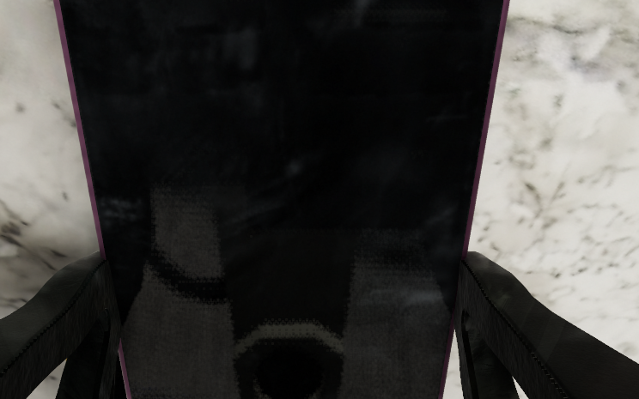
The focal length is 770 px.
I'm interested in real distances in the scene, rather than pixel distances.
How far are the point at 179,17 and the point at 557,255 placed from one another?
0.438ft

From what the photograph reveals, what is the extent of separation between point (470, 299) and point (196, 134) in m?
0.058

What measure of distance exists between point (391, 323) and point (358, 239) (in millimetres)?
23

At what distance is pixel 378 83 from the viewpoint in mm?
127

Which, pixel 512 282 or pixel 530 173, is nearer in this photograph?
pixel 512 282

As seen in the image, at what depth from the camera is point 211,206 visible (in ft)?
0.462

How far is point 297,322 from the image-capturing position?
0.158 meters

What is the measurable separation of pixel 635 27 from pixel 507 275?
0.247 feet

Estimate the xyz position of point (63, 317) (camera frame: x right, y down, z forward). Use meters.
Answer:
(-0.041, 0.019, 0.123)

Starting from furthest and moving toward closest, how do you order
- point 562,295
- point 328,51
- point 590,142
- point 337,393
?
point 562,295
point 590,142
point 337,393
point 328,51

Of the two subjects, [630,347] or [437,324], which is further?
[630,347]

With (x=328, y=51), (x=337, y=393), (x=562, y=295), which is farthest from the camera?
(x=562, y=295)

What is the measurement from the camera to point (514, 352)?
11.8 cm

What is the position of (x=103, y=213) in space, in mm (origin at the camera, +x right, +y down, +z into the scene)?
(-40, 3, 141)

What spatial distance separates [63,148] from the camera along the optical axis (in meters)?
0.191

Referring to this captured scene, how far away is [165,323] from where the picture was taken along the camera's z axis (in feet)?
0.517

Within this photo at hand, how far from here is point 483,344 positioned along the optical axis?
0.486ft

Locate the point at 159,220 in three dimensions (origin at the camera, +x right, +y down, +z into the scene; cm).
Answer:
(-3.0, 0.4, 14.2)

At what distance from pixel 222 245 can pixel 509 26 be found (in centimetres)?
8.4

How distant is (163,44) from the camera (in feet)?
0.401

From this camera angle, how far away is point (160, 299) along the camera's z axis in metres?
0.154

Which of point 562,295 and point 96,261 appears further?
point 562,295

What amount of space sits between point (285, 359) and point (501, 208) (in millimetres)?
74
